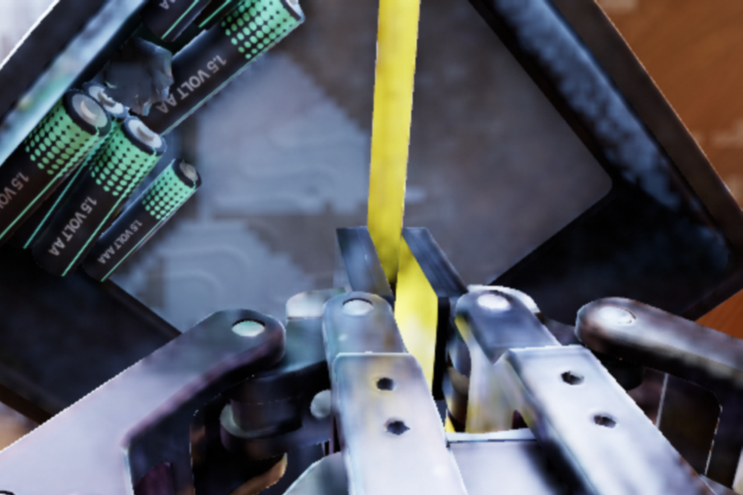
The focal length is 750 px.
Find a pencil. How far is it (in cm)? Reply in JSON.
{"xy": [385, 230], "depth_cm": 15.8}
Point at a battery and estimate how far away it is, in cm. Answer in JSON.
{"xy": [67, 247], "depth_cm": 21.8}
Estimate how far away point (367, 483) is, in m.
0.08
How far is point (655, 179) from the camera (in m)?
0.20
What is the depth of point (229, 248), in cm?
23.8
